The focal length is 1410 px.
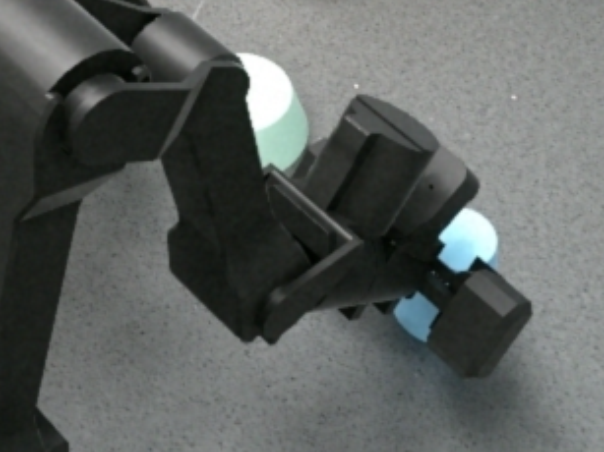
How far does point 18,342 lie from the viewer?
2.064ft

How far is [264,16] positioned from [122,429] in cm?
42.4

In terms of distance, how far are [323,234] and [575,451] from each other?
0.31 m

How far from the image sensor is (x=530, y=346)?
3.391 ft

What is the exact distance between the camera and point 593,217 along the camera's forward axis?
1110mm

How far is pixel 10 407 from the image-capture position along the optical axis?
2.164 feet

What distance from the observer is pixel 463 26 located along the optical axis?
1234 mm

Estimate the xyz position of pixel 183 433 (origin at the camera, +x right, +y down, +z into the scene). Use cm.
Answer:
(-8.2, 14.4, 97.9)

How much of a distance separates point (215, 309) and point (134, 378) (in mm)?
259

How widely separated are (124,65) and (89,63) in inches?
0.78

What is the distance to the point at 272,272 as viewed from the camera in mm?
740

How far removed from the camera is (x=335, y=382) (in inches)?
39.72

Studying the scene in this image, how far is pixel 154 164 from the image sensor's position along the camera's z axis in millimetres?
1127

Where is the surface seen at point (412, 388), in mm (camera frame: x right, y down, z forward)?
(78, 115, 1008)

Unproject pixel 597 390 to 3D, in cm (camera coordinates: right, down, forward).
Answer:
(20.9, 11.6, 101.4)

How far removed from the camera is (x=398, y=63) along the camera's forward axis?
1.20m

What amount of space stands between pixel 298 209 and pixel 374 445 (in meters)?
0.26

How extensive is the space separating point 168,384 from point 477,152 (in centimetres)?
32.6
